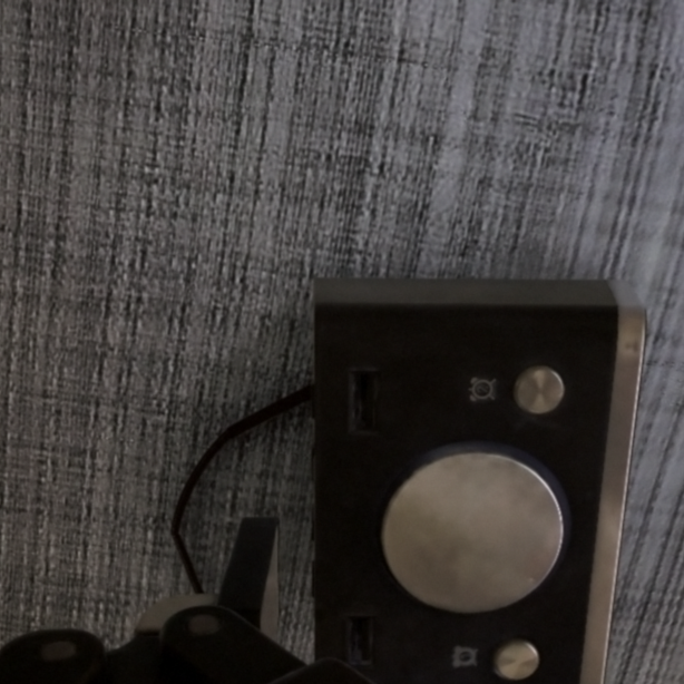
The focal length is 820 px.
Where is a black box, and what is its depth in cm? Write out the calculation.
Pixel: (474, 551)
Edge pixels: (313, 488), (628, 492)
Apparent size = sqrt((628 - 313)^2 + (492 - 488)^2) = 315 px
Real size: about 6.9 cm
Distance from the camera = focal length * real size / apparent size = 820 * 6.9 / 315 = 18.0 cm
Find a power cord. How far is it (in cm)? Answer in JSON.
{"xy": [284, 404], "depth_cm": 23.6}
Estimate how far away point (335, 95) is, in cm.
21.8
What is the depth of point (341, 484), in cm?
18.0
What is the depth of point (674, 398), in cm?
23.8
